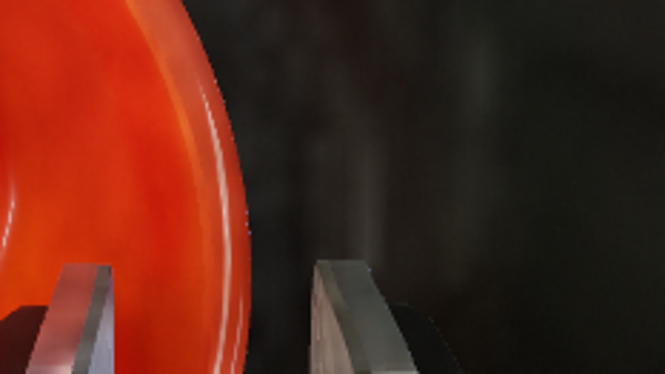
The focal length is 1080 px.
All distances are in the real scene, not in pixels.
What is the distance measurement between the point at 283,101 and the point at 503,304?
51mm

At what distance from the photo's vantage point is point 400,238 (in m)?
0.202

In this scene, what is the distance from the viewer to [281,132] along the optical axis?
19.8 centimetres

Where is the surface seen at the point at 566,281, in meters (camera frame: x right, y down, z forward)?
(0.035, 0.014, 0.170)

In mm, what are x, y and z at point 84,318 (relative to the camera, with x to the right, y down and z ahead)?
(-28, 15, 122)

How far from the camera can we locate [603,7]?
0.440ft

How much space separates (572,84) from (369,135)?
0.052 m

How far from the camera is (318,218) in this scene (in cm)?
20.4

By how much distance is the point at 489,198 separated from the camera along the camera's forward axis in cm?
18.6

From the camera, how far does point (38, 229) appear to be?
17.9cm

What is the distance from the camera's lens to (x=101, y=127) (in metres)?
0.162

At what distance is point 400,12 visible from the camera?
0.183 m

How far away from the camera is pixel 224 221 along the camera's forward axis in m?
0.138

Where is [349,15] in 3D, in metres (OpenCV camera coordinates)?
(0.003, -0.030, 0.188)
